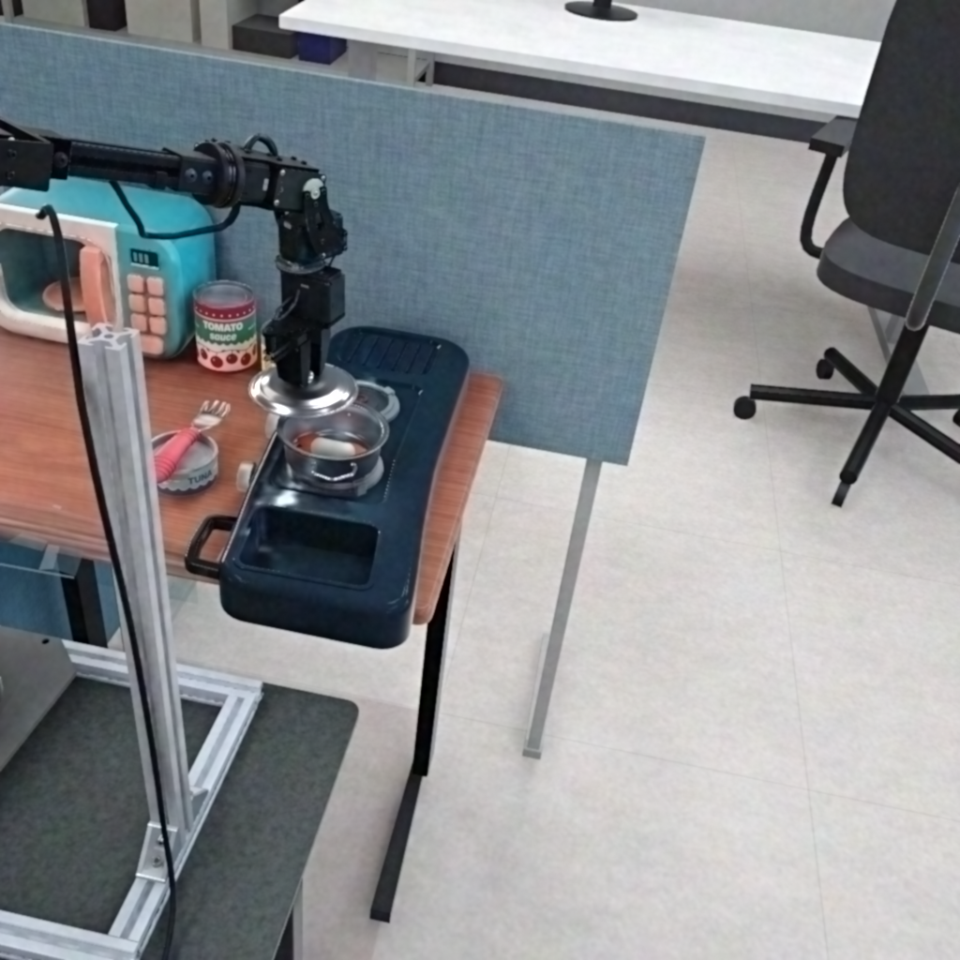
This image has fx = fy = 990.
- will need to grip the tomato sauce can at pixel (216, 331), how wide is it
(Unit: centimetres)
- 6 centimetres.
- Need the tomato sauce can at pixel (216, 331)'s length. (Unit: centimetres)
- 10 centimetres.
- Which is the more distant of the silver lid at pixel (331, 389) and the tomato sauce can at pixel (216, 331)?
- The tomato sauce can.
